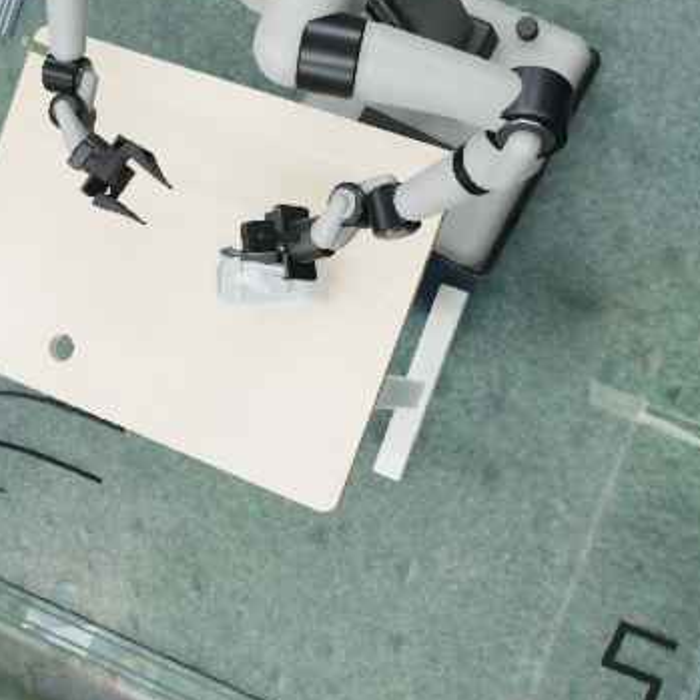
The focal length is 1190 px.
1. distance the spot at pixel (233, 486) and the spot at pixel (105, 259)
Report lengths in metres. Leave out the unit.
0.72
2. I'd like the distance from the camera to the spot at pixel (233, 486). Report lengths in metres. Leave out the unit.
2.55
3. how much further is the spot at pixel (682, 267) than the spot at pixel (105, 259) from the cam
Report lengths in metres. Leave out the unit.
0.31
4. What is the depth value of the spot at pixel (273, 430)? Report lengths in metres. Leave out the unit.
1.90
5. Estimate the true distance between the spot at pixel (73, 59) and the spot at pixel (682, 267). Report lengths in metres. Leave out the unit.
1.23
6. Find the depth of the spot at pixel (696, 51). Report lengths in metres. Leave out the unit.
2.33
